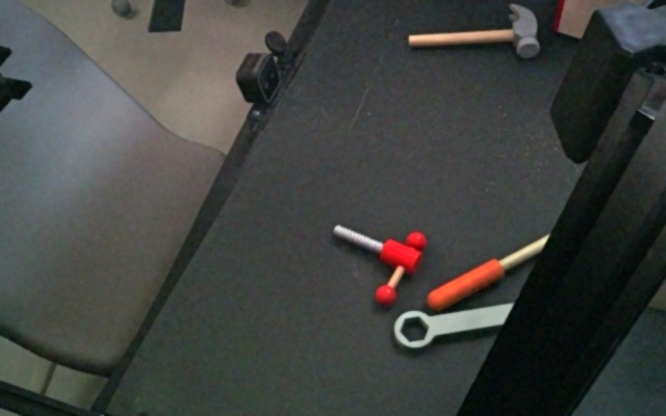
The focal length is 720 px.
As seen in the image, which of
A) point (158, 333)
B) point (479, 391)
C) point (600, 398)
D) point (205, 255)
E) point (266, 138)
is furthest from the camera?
point (266, 138)

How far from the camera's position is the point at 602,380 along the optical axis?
2.074 ft

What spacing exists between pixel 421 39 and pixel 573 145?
2.181ft

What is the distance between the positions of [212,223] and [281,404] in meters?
0.219

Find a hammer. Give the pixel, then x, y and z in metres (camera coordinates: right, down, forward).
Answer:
(518, 39), at (0.225, -0.205, 0.867)

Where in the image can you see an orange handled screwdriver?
[477,277]

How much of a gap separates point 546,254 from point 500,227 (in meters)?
0.469

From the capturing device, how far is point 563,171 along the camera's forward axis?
768 mm

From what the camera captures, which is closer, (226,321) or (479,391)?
(479,391)

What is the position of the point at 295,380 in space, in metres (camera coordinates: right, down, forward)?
(-0.035, 0.158, 0.657)

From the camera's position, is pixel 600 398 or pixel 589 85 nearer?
pixel 589 85

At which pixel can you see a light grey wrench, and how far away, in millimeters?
(447, 323), 664 millimeters

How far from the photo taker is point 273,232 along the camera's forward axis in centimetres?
75.4

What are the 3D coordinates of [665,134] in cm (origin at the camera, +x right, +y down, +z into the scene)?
(10.5, -2.3, 22.5)

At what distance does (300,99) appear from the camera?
34.02 inches

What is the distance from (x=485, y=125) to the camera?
2.674ft

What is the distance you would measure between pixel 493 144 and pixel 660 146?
577mm

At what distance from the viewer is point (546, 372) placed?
0.958 ft

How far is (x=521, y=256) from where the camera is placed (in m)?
0.694

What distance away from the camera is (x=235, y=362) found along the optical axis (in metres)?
0.672
